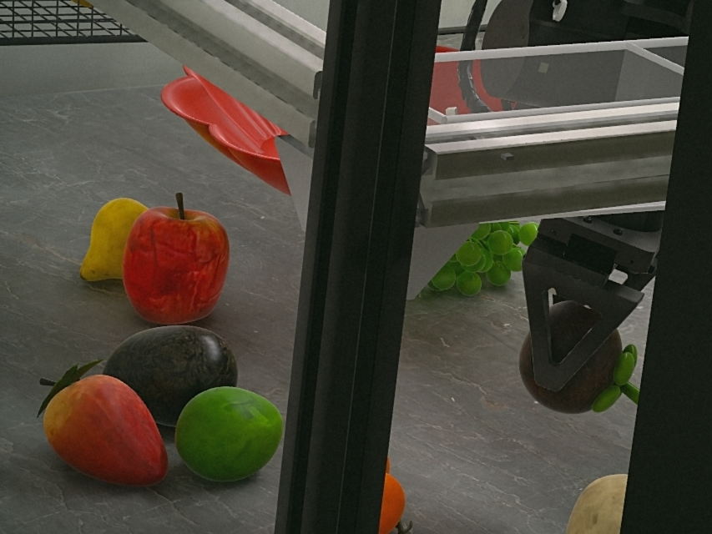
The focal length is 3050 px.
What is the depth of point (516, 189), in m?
1.15
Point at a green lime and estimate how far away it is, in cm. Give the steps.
Position in the image: (229, 421)
Endpoints: (182, 412), (272, 457)
Size in pixels = sqrt((272 - 182)^2 + (457 - 412)^2) = 101 px
True size ≈ 5.9 cm
Distance from the camera = focal length * true size / size in pixels = 3050 * 5.9 / 101 = 178.2 cm
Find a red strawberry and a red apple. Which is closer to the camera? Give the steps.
Red strawberry: pixel (83, 430), depth ≈ 173.4 cm
Red apple: pixel (174, 282), depth ≈ 195.6 cm
Depths: 173.4 < 195.6
Closer: red strawberry
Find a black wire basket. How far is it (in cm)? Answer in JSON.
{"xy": [98, 39], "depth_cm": 154.0}
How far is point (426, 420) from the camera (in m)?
1.88
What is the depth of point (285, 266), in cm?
209.7
